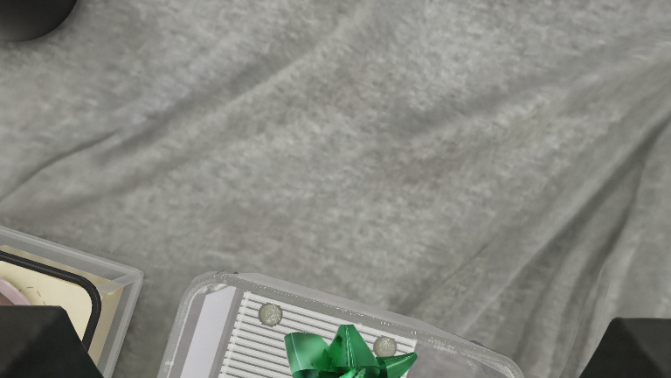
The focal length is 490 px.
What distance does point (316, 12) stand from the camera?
8.45 inches

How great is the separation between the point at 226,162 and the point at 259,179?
0.055ft

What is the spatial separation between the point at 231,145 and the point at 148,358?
0.321ft

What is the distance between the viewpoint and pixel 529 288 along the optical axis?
0.217 metres

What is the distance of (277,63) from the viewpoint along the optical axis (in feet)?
0.677

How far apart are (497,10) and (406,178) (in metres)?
0.086

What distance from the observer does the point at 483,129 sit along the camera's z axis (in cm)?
20.6

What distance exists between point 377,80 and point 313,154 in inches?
1.65

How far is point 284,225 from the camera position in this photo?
0.694ft

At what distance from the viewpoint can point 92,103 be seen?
0.211 metres

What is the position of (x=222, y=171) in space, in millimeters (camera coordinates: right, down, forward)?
(-49, -7, 210)

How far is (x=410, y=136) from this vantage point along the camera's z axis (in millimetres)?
205

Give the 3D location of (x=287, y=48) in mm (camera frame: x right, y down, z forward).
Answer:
(-21, -60, 211)

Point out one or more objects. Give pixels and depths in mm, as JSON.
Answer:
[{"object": "clear tray", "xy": [112, 306], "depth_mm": 173}]

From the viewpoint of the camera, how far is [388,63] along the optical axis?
209 millimetres
